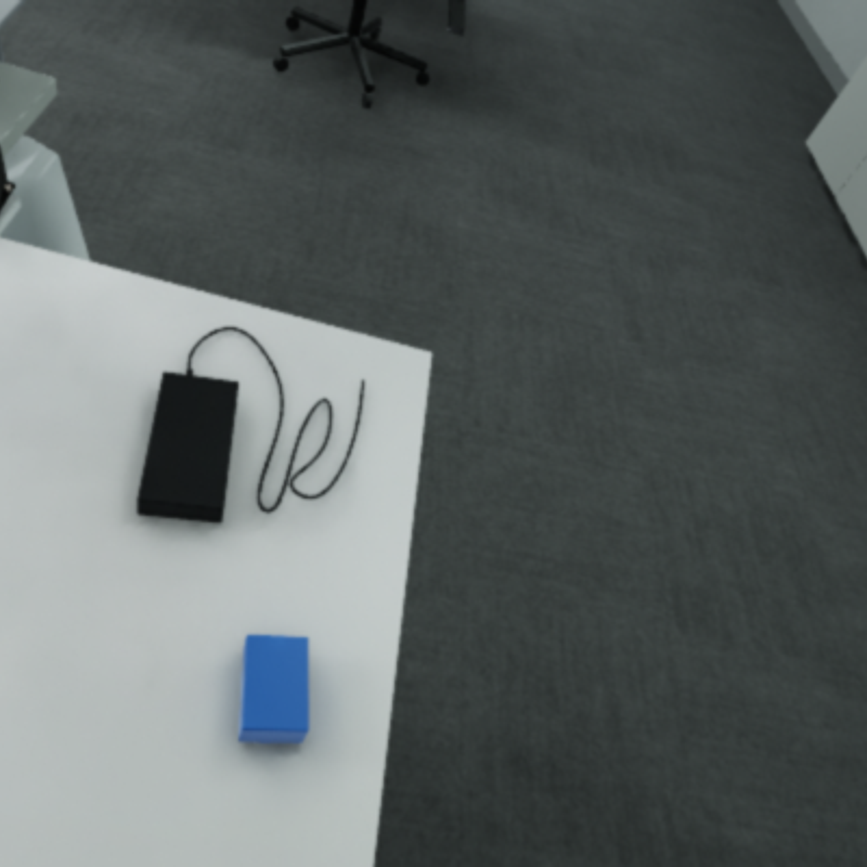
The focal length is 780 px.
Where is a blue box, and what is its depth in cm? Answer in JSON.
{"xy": [276, 679], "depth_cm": 72.0}
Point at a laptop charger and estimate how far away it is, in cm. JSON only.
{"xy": [198, 404], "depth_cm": 90.7}
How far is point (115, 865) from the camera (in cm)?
63.1
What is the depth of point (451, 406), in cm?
209.7
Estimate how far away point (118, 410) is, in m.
0.91
